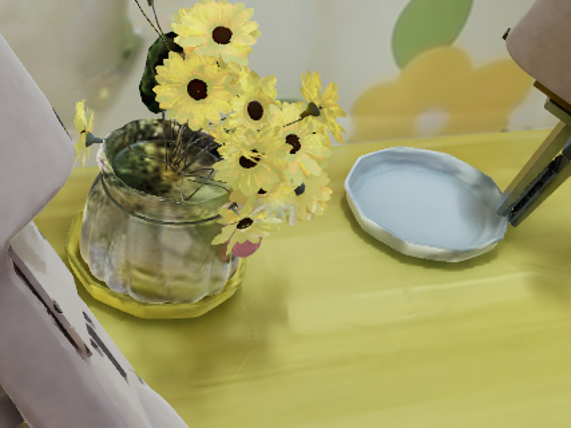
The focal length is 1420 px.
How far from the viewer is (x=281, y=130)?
0.715 meters

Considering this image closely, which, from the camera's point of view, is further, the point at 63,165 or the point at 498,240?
the point at 498,240

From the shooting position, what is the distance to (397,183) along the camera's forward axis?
0.953 meters

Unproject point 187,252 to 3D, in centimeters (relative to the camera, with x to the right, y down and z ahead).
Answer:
(-5.4, 2.1, 78.4)

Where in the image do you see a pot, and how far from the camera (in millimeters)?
(175, 175), 796 millimeters

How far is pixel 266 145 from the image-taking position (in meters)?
0.685

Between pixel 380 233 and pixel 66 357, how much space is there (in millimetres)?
597

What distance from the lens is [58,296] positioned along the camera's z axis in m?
0.314

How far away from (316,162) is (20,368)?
0.424 meters

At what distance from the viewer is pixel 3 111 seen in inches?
11.61

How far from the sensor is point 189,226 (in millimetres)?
781

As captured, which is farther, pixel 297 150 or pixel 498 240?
pixel 498 240

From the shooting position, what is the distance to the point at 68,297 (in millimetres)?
328

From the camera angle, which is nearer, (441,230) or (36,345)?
(36,345)

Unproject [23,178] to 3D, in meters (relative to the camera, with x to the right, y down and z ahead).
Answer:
(-0.054, -0.007, 0.295)

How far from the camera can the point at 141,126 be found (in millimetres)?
821

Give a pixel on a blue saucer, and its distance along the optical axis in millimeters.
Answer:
(466, 201), 951 millimeters

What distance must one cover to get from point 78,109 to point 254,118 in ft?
0.305

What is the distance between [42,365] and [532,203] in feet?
2.095
